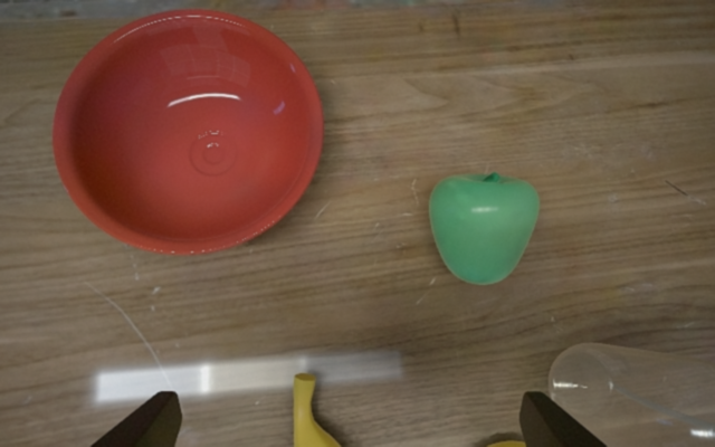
distance from camera to the red bowl at (198, 89)? (Unit: cm) Just the number. 29.7
what is distance between the green apple at (487, 221) and the banana at (302, 414)
(Unit: cm) Just the number. 16.8
Figure out whether the spot at (518, 126) or the green apple at (487, 221) is nearer the camera. green apple at (487, 221)
How far is the red bowl at (198, 89) from the spot at (398, 218)? (Unit: cm) Just the number. 17.7
If you measured straight from the spot at (698, 244) to the spot at (149, 127) with a ruler, what would you get? (Unit: cm) Just the number. 43.3
